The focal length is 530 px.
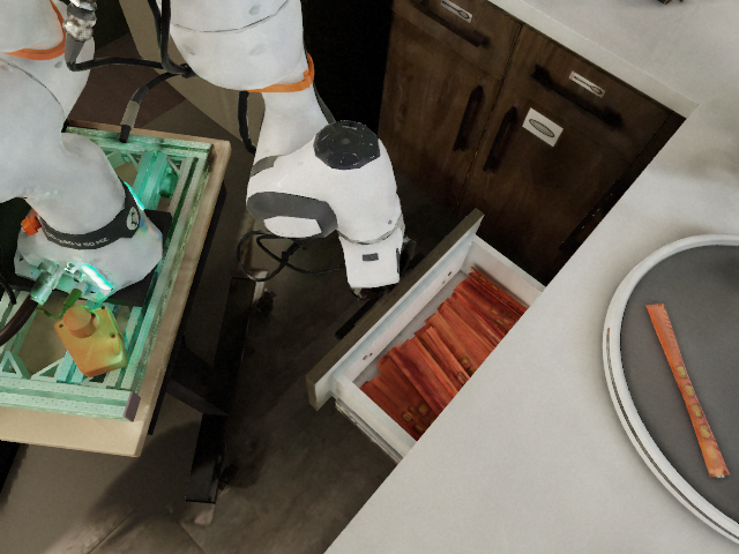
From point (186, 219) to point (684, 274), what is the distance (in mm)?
804

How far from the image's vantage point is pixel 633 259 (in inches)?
32.29

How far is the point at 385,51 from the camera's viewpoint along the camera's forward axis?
1718 millimetres

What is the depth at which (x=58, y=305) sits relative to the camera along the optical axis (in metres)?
0.87

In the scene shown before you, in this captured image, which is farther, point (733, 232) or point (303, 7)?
point (303, 7)

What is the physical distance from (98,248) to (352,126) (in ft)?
1.38

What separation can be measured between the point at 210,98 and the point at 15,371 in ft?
4.17

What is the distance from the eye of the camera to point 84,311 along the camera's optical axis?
0.76 m

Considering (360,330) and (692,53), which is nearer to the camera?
(360,330)

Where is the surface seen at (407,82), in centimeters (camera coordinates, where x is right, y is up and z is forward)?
(10.7, 55.5, 149.8)

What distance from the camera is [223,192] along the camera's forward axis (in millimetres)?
1073

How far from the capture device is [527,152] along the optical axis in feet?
4.49

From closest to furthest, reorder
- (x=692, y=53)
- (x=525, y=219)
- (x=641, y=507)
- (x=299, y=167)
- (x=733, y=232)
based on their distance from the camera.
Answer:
1. (x=299, y=167)
2. (x=641, y=507)
3. (x=733, y=232)
4. (x=692, y=53)
5. (x=525, y=219)

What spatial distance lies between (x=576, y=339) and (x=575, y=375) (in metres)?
0.05

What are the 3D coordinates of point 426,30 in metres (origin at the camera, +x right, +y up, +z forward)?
(0.143, 0.618, 1.318)

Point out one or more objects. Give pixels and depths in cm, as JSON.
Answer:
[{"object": "cabinet door", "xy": [450, 96], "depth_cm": 141.6}, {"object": "reddish-orange packet", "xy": [427, 390], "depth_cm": 83.4}, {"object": "drawer", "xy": [622, 114], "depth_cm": 110.5}]

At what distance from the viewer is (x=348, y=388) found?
76.1 centimetres

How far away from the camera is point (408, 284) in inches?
32.31
